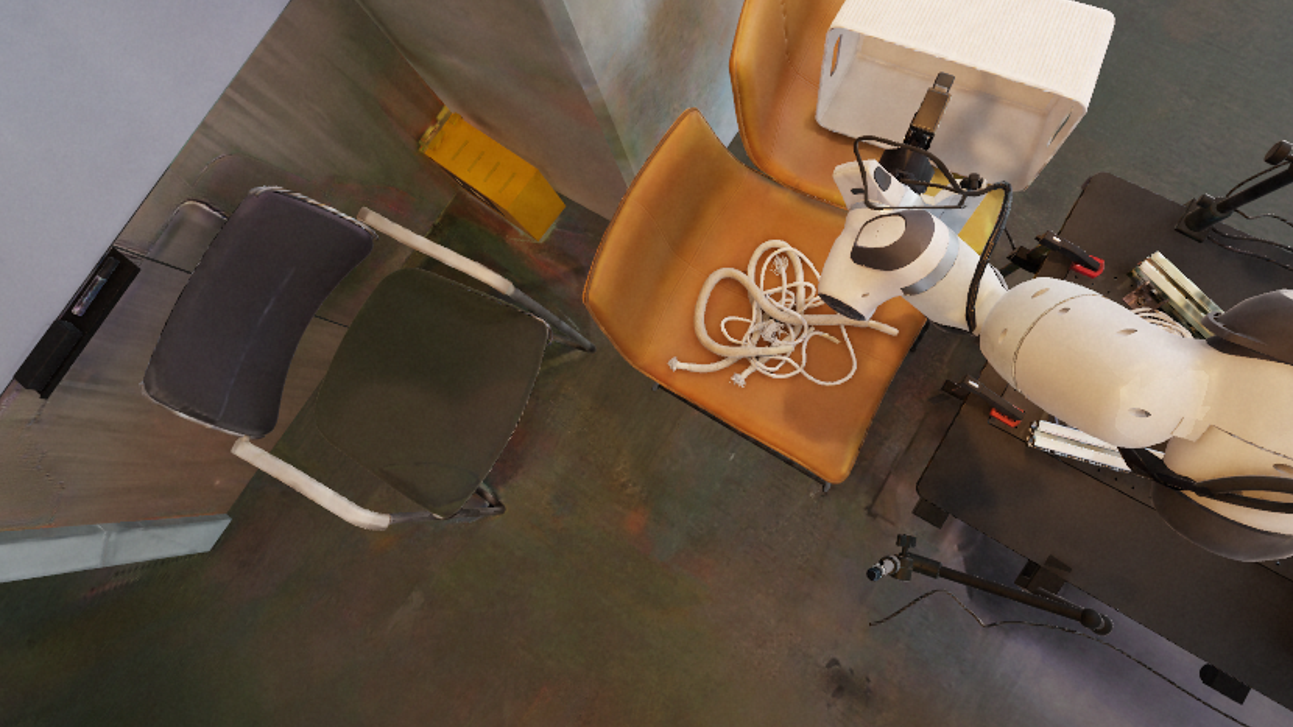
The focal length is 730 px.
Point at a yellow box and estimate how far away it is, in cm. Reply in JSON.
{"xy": [483, 172], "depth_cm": 192.9}
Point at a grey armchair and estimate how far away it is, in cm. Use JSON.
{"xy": [246, 296], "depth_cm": 142.9}
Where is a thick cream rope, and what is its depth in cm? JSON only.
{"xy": [703, 341], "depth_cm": 130.2}
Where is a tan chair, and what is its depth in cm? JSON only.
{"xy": [714, 193], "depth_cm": 128.7}
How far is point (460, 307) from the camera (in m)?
1.68
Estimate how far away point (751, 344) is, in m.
1.29
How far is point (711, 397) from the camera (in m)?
1.28
